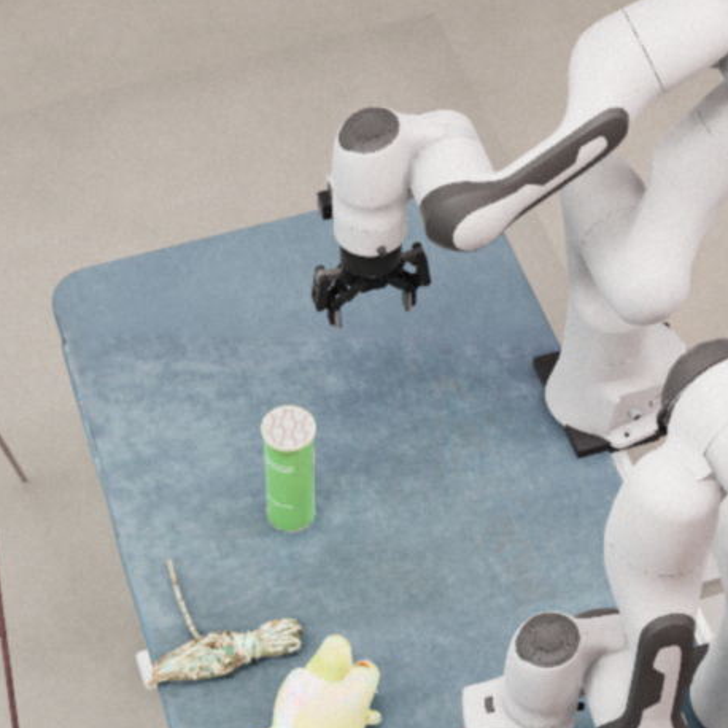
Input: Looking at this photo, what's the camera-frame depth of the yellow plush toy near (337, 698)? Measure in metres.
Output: ~2.67 m
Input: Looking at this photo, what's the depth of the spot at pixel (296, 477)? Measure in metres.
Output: ~2.84 m
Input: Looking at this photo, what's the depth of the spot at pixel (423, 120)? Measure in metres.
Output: ~2.55 m
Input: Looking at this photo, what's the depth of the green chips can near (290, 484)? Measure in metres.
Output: ~2.85 m
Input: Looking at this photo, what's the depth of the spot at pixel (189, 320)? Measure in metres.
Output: ~3.16 m
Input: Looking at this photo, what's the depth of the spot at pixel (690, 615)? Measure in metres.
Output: ~2.31 m
